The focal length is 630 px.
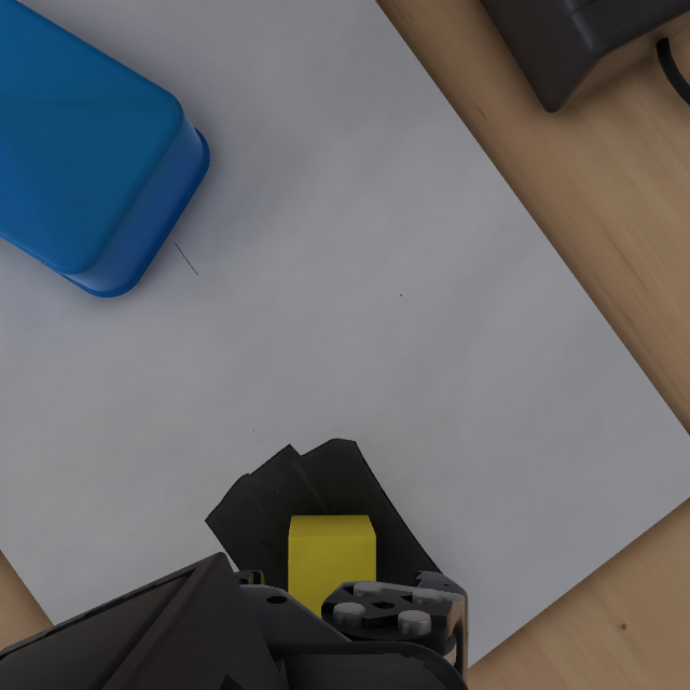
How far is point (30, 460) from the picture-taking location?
0.199 metres

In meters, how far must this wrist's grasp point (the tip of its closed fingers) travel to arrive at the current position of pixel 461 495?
0.055

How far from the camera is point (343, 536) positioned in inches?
7.03

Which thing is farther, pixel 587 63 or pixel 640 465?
pixel 640 465

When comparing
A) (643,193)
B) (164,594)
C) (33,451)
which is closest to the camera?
(164,594)

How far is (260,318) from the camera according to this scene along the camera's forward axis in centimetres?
20.5

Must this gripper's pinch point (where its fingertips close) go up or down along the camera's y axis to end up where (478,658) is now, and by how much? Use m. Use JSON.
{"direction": "down", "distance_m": 0.034}

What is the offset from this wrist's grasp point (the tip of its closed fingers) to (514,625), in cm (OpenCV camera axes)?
(6.0, 2.4, 2.8)

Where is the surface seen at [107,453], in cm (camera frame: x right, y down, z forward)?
(-7.5, 3.4, 20.1)

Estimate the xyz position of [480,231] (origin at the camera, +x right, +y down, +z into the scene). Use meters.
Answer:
(0.045, -0.038, 0.210)

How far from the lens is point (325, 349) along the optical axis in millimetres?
206

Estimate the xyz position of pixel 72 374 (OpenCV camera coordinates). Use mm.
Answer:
(-87, 9, 201)

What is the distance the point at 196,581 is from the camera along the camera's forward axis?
0.064 metres

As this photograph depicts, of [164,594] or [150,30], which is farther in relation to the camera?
[150,30]

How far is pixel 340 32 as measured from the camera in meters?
0.211

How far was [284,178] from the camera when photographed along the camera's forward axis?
20.8cm

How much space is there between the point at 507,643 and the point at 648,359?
0.107 m

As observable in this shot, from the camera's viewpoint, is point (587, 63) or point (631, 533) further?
point (631, 533)

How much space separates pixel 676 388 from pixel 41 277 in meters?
0.215

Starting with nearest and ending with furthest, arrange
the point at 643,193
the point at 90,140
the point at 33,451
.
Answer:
the point at 90,140 < the point at 33,451 < the point at 643,193

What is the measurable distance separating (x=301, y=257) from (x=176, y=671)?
0.166 m

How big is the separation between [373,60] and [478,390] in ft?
0.378

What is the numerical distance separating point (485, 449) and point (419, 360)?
0.118 feet

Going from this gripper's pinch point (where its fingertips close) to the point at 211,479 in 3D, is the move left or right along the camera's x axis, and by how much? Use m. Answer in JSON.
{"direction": "left", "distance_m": 0.037}

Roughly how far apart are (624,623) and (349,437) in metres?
0.113

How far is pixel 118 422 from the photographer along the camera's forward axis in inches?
7.92

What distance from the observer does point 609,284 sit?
21.8 centimetres
